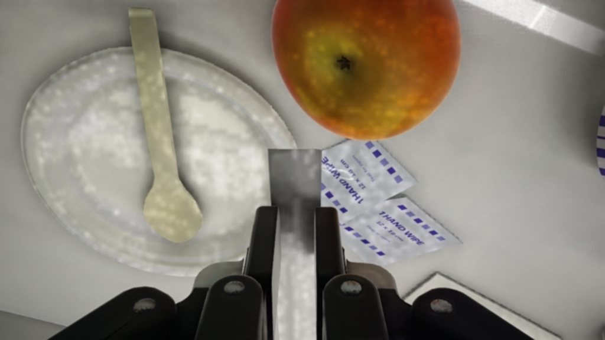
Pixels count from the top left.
the cream spoon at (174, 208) depth along approach from fingertips ... 13 centimeters
the cream spoon L-R distance from jaws ... 7 centimeters to the left
gripper tip distance to the hand wipe packet at (401, 231) ... 16 centimeters
